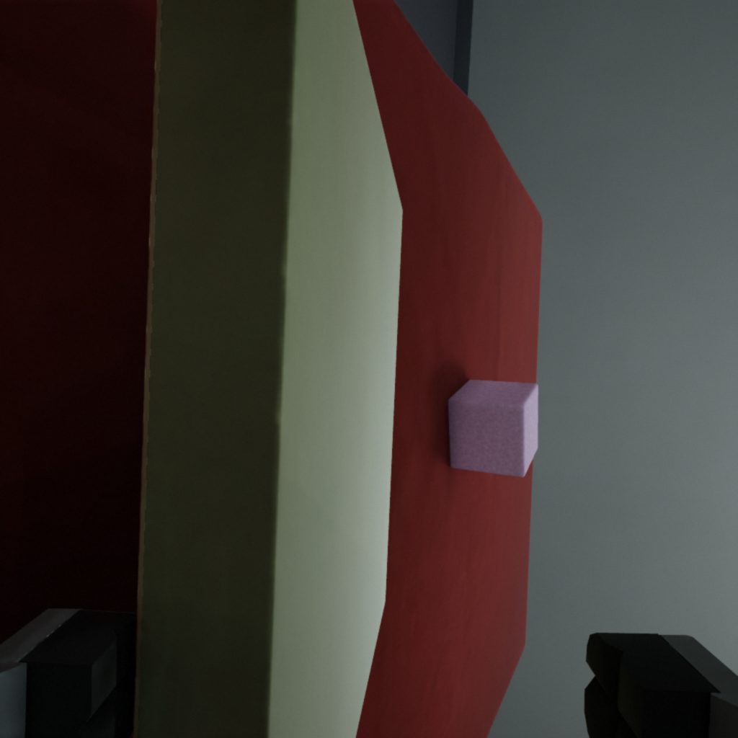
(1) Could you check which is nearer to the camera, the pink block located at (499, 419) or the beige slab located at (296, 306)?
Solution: The beige slab
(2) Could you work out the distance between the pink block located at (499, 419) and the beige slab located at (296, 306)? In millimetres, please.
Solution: Approximately 338 mm
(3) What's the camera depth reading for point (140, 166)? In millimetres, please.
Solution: Approximately 152 mm
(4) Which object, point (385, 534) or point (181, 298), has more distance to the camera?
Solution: Point (385, 534)
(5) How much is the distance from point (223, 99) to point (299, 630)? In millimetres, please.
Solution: Approximately 84 mm
